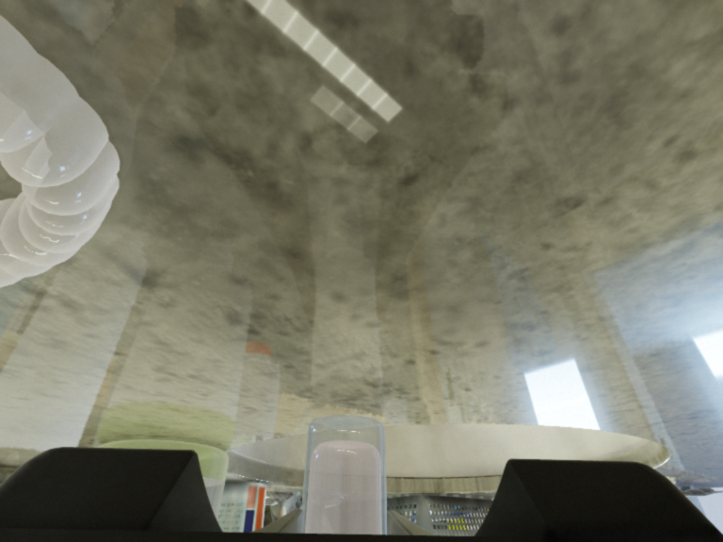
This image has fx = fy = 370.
Not the pixel distance, the real one: how far is pixel column 602, row 410 from pixel column 129, row 282? Reply in plain English.
=> Straight line: 7.9 inches.
Compare the depth of pixel column 76, row 358 and pixel column 38, row 396; which is closer to the camera? Reply in plain English.
=> Pixel column 76, row 358, I think.
Report the depth value at pixel column 338, row 314. Reply in plain English.
=> Depth: 3.8 inches.
Tell me how far into the scene pixel column 602, row 410 sits, measured from the camera. Reply in plain English.
=> The camera is 7.0 inches from pixel column 602, row 410.
